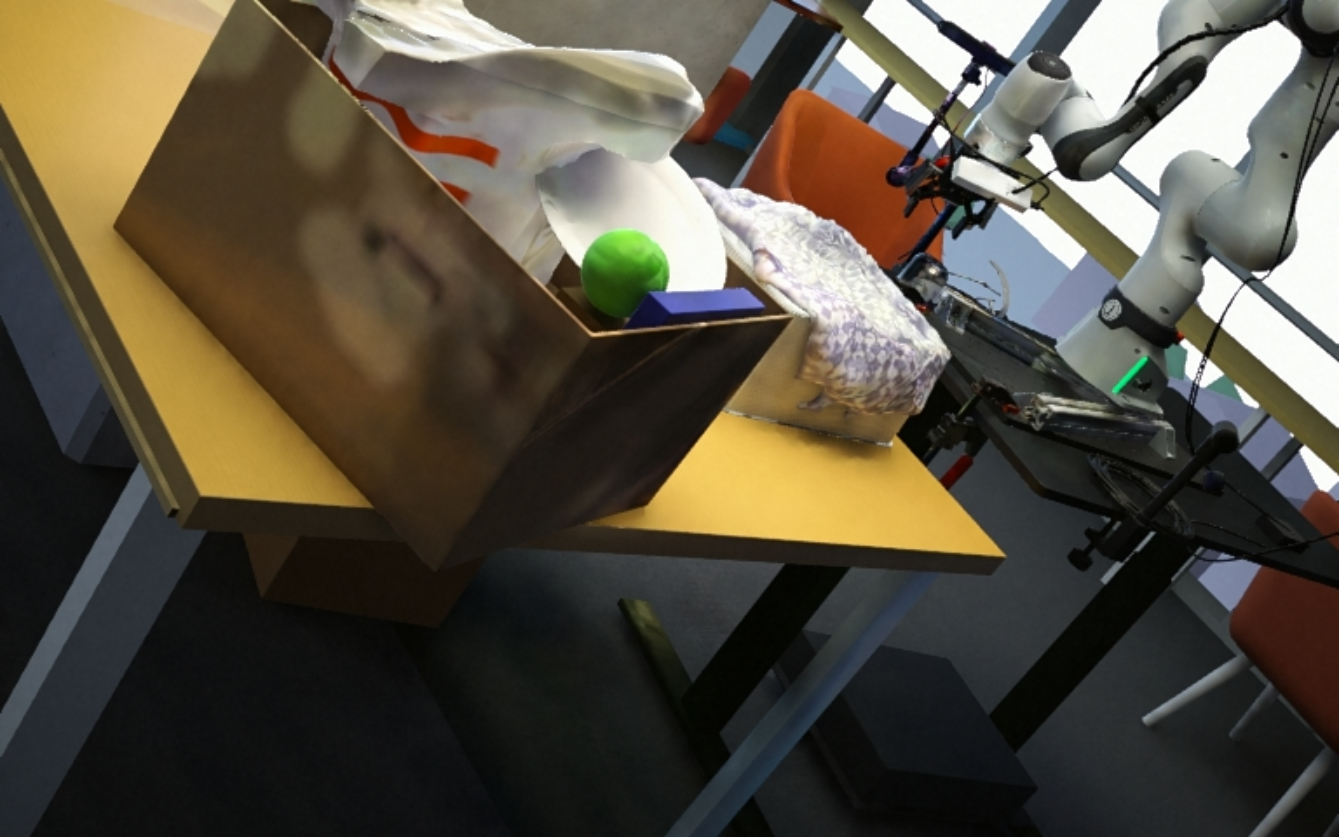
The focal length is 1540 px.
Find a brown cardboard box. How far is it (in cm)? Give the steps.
Pixel: (229, 201)
Edge pixels: (151, 153), (675, 470)
Size in pixels = sqrt((675 - 151)^2 + (470 - 153)^2) = 612 px
True size: about 58.1 cm
Depth = focal length * true size / size in pixels = 1540 * 58.1 / 612 = 146.2 cm
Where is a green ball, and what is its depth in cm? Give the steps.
Pixel: (644, 265)
Edge pixels: (587, 296), (657, 244)
Size in pixels = sqrt((657 - 587)^2 + (296 - 244)^2) = 87 px
True size: about 7.7 cm
Depth = focal length * true size / size in pixels = 1540 * 7.7 / 87 = 136.3 cm
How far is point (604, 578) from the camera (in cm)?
299.4
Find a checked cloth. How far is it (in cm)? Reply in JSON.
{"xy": [822, 262], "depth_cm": 213.1}
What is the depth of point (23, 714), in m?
1.37
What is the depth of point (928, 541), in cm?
201.4
